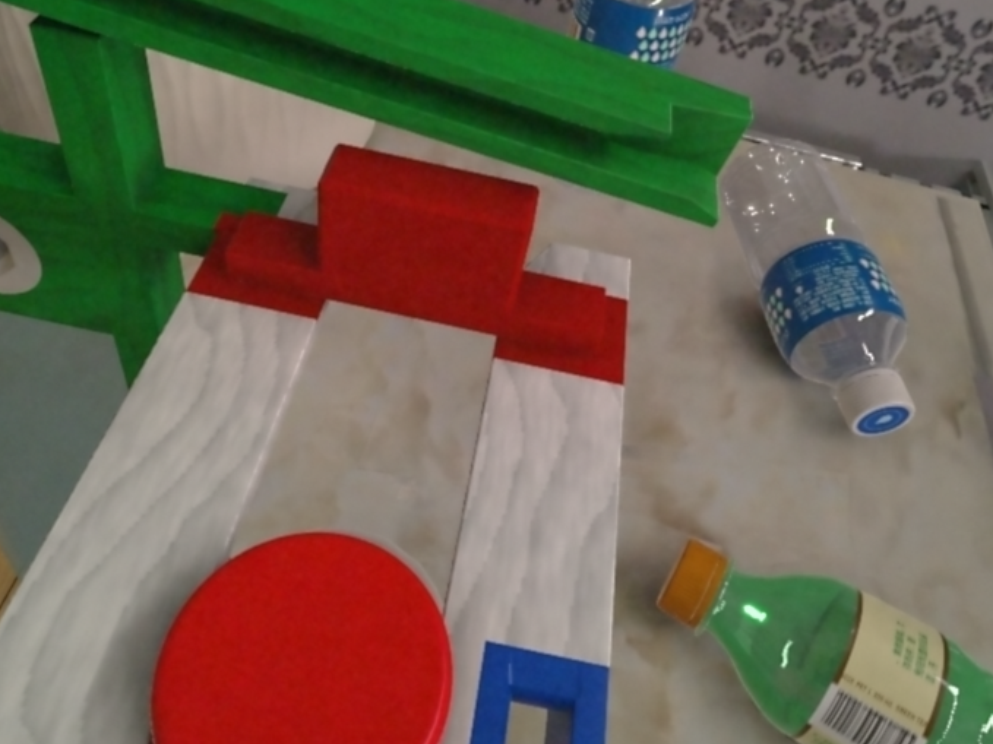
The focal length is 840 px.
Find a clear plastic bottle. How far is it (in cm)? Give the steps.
Pixel: (772, 202)
Edge pixels: (759, 295), (865, 242)
Span in the image = sqrt((865 - 759)^2 + (295 - 242)^2) = 119 px
True span ≈ 5.9 cm
Depth = focal length * true span / span in the image = 840 * 5.9 / 119 = 41.6 cm
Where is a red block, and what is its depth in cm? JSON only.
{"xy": [442, 238], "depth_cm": 11.7}
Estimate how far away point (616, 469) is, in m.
0.117
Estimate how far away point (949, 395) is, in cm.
45.1
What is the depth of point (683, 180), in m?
0.117
